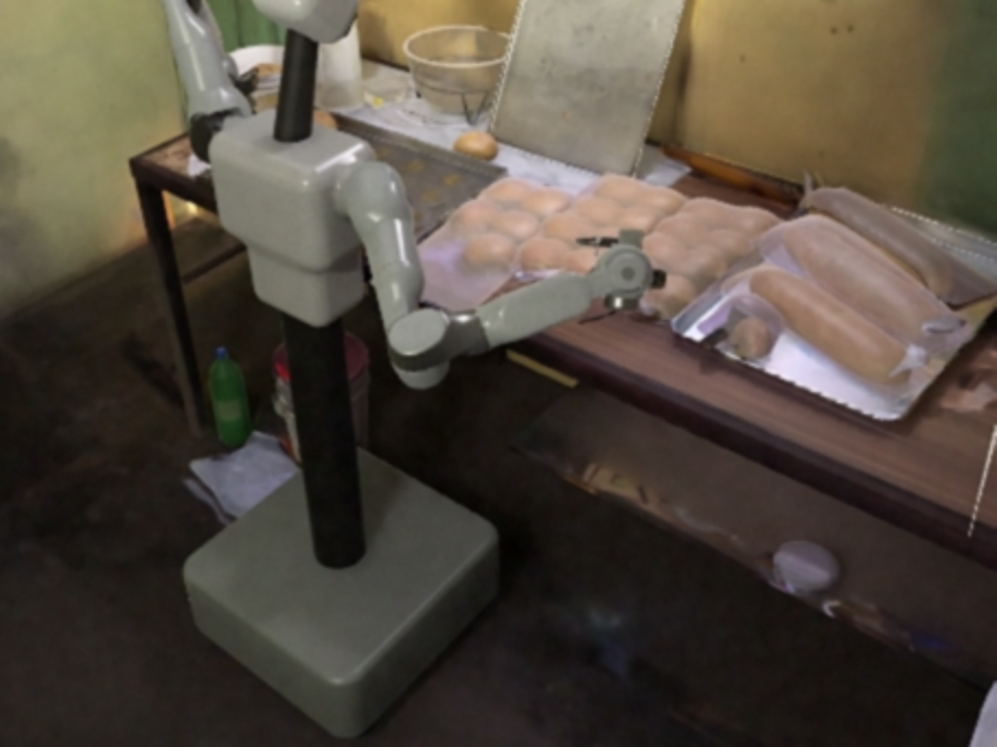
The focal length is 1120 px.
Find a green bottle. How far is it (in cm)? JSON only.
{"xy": [228, 421], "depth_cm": 336.0}
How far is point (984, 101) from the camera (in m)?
2.34
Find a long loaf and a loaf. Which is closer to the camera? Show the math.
Long loaf: pixel (844, 358), depth ≈ 206.1 cm
Loaf: pixel (849, 209), depth ≈ 243.6 cm
Depths: 206.1 < 243.6
Closer to the camera: long loaf
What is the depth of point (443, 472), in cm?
329.6
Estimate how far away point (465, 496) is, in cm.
320.9
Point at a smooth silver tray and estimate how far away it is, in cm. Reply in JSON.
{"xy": [800, 371], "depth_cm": 210.3}
